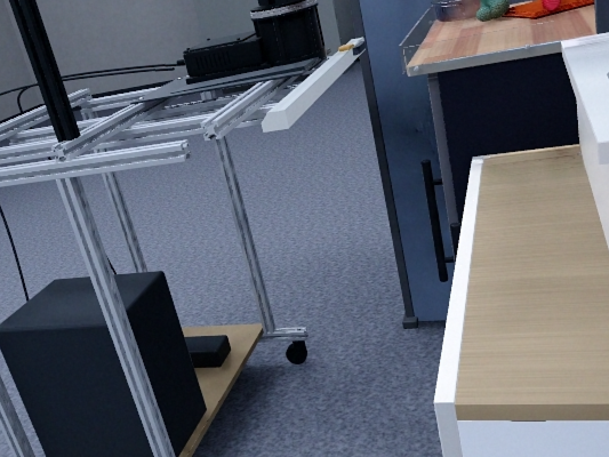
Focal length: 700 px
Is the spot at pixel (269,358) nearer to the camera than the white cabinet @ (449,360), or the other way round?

The white cabinet @ (449,360).

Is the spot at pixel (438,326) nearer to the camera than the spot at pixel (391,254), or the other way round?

The spot at pixel (438,326).

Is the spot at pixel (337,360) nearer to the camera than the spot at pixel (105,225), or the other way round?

The spot at pixel (337,360).

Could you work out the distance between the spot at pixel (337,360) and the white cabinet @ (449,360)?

0.94 m.

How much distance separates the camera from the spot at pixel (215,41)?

1.03 m.

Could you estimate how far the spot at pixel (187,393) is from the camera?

1.10 m.

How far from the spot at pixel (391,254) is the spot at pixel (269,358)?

0.50 m.

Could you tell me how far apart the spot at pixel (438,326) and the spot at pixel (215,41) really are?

0.73 m.

